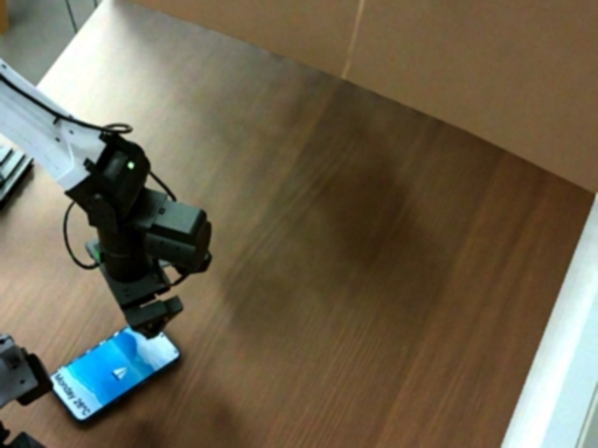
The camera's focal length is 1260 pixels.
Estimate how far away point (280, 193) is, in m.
1.78
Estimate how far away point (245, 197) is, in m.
1.77
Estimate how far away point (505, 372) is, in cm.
166.2
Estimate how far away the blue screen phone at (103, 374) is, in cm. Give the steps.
True span ≈ 16.1 cm
Edges: (60, 403), (165, 333)
Apparent span = √((165 − 60)² + (403 − 333)²) = 126 px
Depth = focal length × true span / apparent span = 1260 × 16.1 / 126 = 161.0 cm
